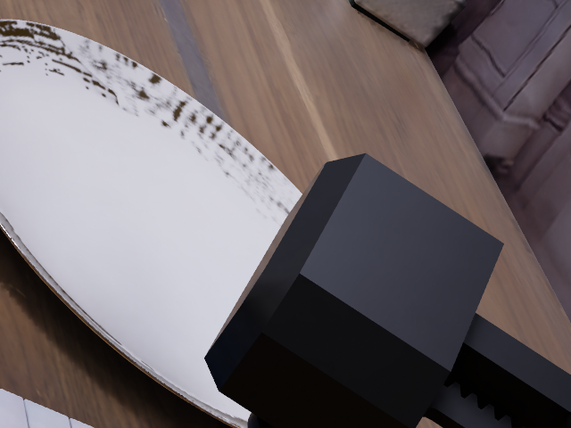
**Question:** Is pixel (416, 63) nearer the camera than pixel (560, 404), or is it the reverse?
**Answer:** The nearer one is pixel (560, 404).

**Question:** Is pixel (350, 45) in excess of 70 cm from the lens?
**Answer:** Yes

**Question:** How far away from the viewer does pixel (359, 196) sit? Measure in cm.
**Answer:** I'd estimate 39.0 cm.

**Question:** Is pixel (296, 82) less than 90 cm out from the lens?
**Answer:** No

**Question:** What's the 3D distance pixel (350, 45) to pixel (416, 63)? Measure in cm.
**Answer:** I get 8.5 cm.

**Question:** Pixel (394, 267) vs pixel (550, 137): is the first one nearer the camera?
**Answer:** Yes

**Question:** I'm wondering how far pixel (550, 137) is from pixel (359, 196). Measure in cm.
**Answer:** Roughly 88.6 cm.

